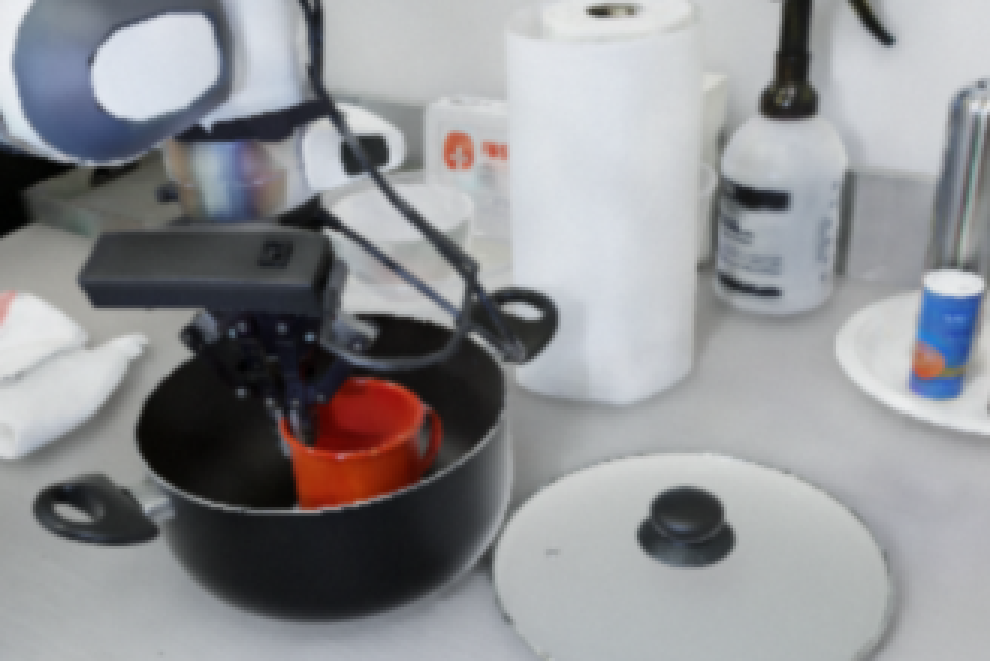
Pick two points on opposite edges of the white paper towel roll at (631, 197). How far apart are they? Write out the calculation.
True size: about 13.9 cm
Edge pixels: (510, 197), (699, 197)
Apparent size = 699 - 510 = 189 px
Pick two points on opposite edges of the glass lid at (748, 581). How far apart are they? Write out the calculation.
True size: about 24.4 cm
Edge pixels: (488, 581), (892, 581)
Apparent size = 892 - 488 = 404 px
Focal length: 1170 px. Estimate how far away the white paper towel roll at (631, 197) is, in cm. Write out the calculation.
Depth = focal length * true size / apparent size = 1170 * 13.9 / 189 = 86.0 cm
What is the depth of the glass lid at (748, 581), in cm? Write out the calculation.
Depth = focal length * true size / apparent size = 1170 * 24.4 / 404 = 70.7 cm
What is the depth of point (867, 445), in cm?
84.9
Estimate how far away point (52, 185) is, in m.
1.361
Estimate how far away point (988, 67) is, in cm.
93.1
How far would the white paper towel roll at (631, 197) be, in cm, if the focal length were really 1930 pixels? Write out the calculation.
Depth = focal length * true size / apparent size = 1930 * 13.9 / 189 = 141.9 cm
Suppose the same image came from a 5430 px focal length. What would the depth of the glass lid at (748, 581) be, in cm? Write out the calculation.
Depth = focal length * true size / apparent size = 5430 * 24.4 / 404 = 328.0 cm
